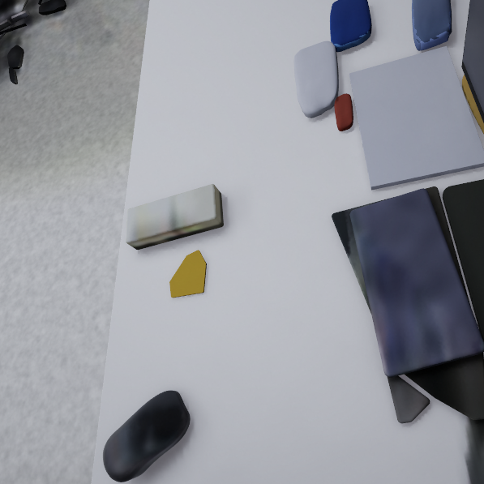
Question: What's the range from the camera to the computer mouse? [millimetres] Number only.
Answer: 435

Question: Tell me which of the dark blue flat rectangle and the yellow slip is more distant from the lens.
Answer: yellow slip

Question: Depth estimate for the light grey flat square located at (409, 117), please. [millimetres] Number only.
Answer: 517

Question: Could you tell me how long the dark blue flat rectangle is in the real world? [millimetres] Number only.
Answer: 200

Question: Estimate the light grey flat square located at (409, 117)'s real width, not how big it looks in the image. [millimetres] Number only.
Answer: 142

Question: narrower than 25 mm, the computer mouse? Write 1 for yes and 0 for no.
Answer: 0

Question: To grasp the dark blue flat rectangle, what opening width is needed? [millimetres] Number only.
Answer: 99

